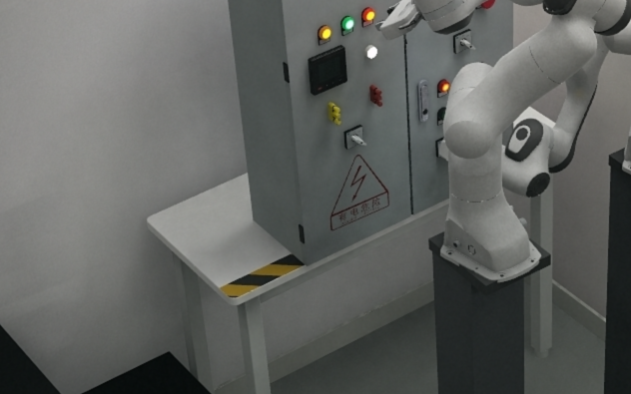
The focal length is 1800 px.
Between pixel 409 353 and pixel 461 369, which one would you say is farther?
pixel 409 353

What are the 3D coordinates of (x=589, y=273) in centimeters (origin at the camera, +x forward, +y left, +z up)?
(526.0, -80.0, -22.4)

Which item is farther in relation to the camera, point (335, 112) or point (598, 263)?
point (598, 263)

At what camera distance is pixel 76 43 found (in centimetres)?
432.5

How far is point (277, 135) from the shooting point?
430.1 cm

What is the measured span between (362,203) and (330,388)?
0.951m

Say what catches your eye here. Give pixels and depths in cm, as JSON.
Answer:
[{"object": "cabinet panel", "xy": [331, 175], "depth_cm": 434.9}]

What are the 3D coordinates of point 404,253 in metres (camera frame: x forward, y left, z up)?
(5.366, -0.266, -0.170)

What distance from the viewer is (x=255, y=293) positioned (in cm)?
440.6

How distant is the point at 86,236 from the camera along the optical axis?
4.625m

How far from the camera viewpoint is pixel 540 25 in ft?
16.324

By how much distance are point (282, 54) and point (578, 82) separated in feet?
2.344

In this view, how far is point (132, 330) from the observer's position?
487.1 cm

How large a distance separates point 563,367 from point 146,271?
1286 mm

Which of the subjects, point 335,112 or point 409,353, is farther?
point 409,353

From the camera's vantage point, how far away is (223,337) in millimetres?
5086

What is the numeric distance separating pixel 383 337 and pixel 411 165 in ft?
3.406

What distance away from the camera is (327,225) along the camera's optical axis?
14.513ft
